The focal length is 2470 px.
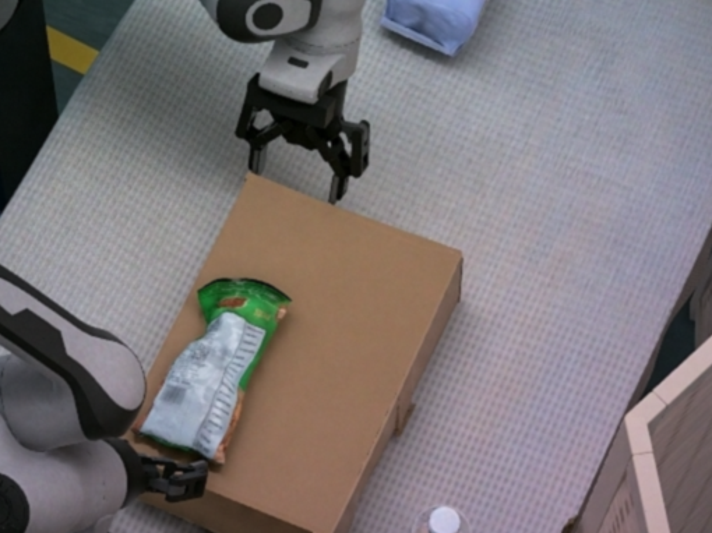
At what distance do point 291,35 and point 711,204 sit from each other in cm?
60.1

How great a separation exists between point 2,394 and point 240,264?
0.442 metres

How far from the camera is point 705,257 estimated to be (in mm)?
2888

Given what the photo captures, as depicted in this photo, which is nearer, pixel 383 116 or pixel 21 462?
pixel 21 462

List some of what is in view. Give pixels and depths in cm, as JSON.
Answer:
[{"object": "snack packet", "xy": [183, 412], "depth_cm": 254.8}]

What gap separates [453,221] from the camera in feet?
9.266

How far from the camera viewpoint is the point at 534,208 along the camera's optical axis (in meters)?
2.835

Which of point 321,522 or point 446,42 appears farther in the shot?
point 446,42

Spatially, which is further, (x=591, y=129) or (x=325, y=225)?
(x=591, y=129)

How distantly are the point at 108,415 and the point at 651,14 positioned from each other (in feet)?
3.284

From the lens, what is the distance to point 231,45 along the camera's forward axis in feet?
9.526

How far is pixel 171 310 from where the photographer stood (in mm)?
2763

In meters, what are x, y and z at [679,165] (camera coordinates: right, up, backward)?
(0.375, 0.117, -2.867)

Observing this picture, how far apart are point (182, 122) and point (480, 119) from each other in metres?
0.348

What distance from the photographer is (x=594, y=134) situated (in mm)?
2878

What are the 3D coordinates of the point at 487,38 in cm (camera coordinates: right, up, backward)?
(15.6, 27.0, -292.3)

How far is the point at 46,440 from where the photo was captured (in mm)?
2289

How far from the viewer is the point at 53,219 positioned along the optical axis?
2.802 meters
